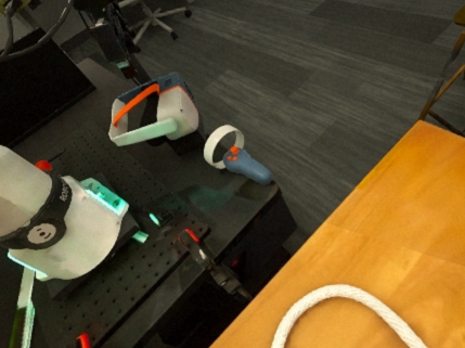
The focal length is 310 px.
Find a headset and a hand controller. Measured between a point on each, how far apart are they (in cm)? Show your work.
Headset: pixel (165, 110), depth: about 61.0 cm
Hand controller: pixel (239, 159), depth: about 61.6 cm
Difference in the image plane: about 17.4 cm
Depth difference = 61.6 - 61.0 = 0.6 cm
Total distance = sqrt(difference in the image plane^2 + depth difference^2) = sqrt(17.4^2 + 0.6^2) = 17.4 cm
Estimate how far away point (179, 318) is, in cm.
106.6
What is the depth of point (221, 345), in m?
0.446
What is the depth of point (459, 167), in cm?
51.0
